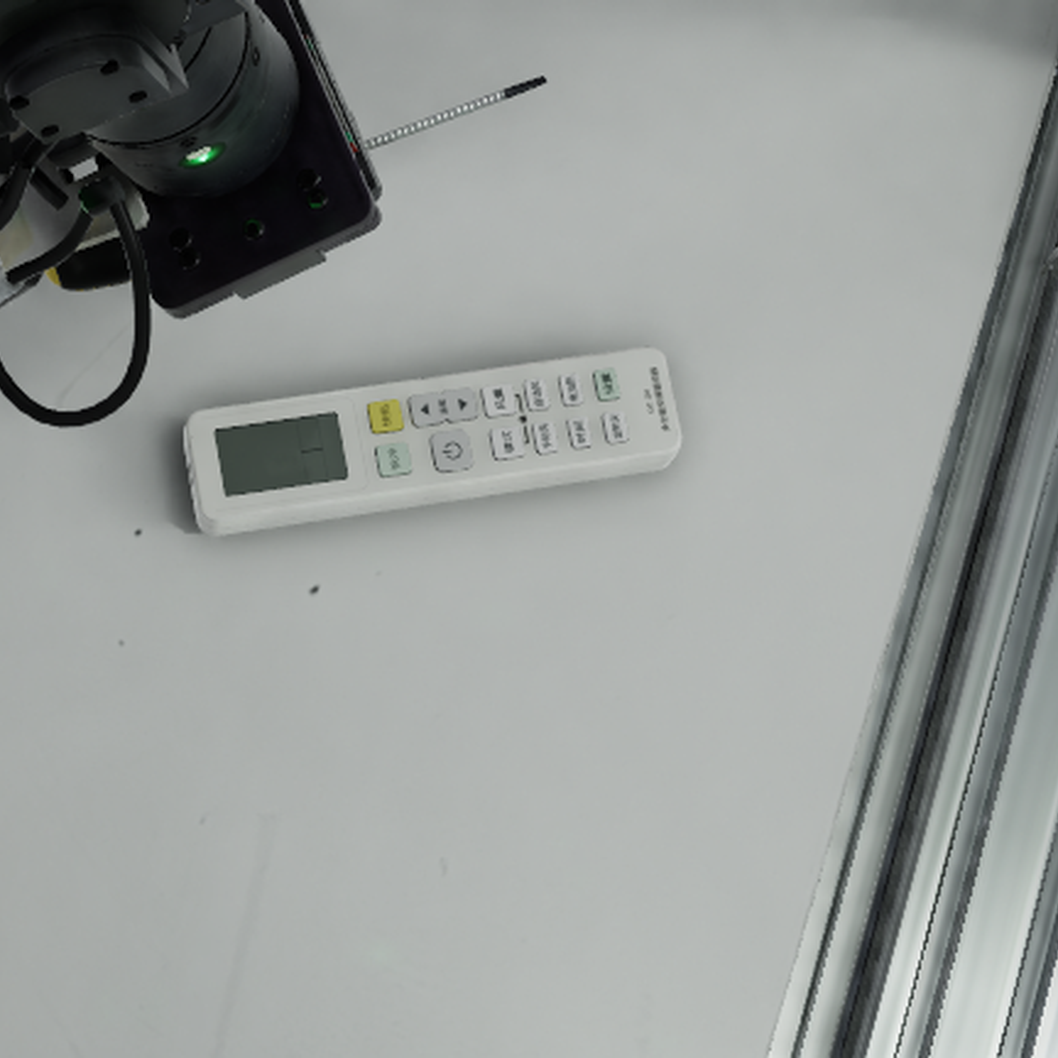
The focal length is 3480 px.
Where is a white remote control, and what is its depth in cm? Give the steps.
Location: (581, 407)
Opposite edges: (188, 475), (675, 406)
Size in the image = sqrt((675 - 188)**2 + (475 - 406)**2) = 492 px
True size ~ 15.1 cm
Distance = focal length * true size / size in the image = 3480 * 15.1 / 492 = 106.8 cm
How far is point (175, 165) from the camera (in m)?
0.901
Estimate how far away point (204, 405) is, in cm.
107.3
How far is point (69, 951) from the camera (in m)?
1.024
